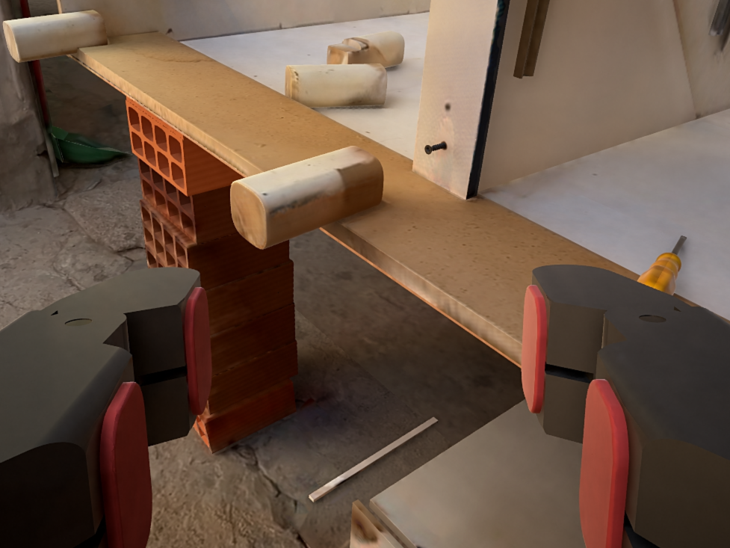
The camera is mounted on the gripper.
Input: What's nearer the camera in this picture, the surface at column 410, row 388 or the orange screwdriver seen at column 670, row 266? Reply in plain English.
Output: From the camera's viewpoint, the closer of the surface at column 410, row 388 and the orange screwdriver seen at column 670, row 266 is the orange screwdriver seen at column 670, row 266.
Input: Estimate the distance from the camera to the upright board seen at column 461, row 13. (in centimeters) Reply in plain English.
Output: The depth at the upright board seen at column 461, row 13 is 54.0cm.
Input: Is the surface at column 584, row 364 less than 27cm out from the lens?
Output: yes
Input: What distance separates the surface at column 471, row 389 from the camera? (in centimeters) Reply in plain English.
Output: Along the camera's viewing axis, the surface at column 471, row 389 is 150.7cm out.
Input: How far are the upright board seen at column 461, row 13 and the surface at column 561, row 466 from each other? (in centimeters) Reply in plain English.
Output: As the crow flies, the upright board seen at column 461, row 13 to the surface at column 561, row 466 is 63.3cm.
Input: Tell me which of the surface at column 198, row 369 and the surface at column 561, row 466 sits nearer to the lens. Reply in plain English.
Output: Between the surface at column 198, row 369 and the surface at column 561, row 466, the lens is nearest to the surface at column 198, row 369.
